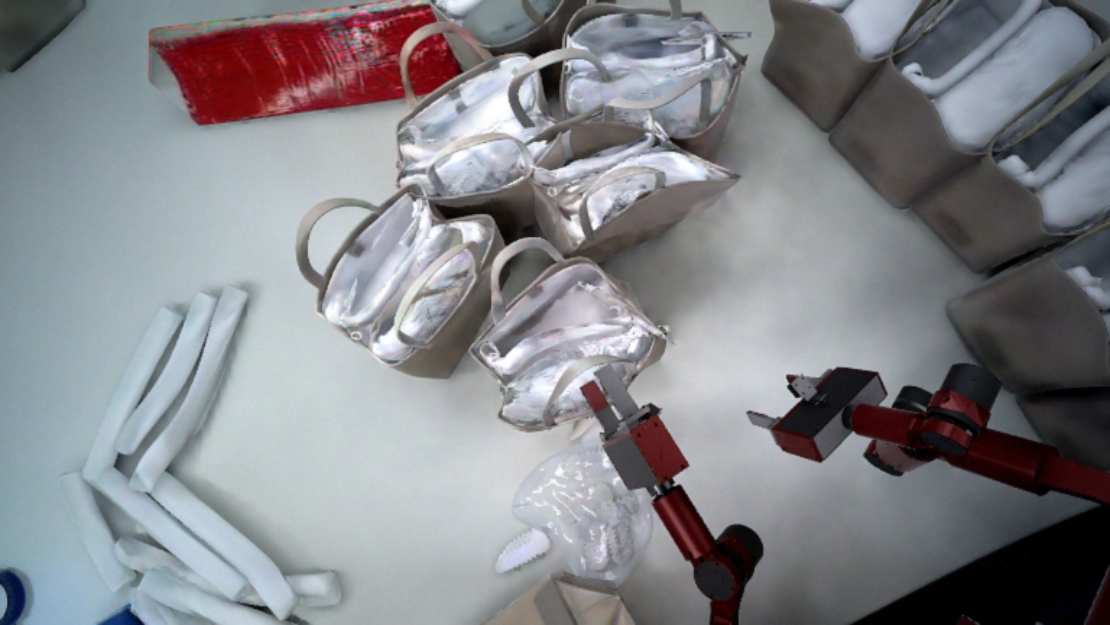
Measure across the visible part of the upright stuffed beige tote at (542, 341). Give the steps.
Real span ≈ 24.7 cm
Edge pixels: (498, 384), (611, 276)
Span in the image = √((611 − 498)² + (384 − 276)²) = 156 px
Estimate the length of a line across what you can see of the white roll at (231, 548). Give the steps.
Real span ≈ 38.8 cm
Edge pixels: (160, 479), (294, 609)
Span in the image = √((294 − 160)² + (609 − 479)²) = 187 px
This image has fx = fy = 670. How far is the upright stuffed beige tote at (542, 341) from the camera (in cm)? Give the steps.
Distance from the camera = focal length × real span ÷ span in the image = 670 × 24.7 ÷ 156 = 106.1 cm
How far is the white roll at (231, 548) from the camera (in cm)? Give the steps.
Distance from the camera = focal length × real span ÷ span in the image = 670 × 38.8 ÷ 187 = 139.0 cm
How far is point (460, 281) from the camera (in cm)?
109.1
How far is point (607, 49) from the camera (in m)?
1.190
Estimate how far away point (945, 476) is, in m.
1.236
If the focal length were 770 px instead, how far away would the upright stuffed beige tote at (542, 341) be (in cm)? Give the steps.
Distance from the camera = focal length × real span ÷ span in the image = 770 × 24.7 ÷ 156 = 121.9 cm
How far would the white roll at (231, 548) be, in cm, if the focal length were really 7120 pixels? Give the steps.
Distance from the camera = focal length × real span ÷ span in the image = 7120 × 38.8 ÷ 187 = 1477.3 cm
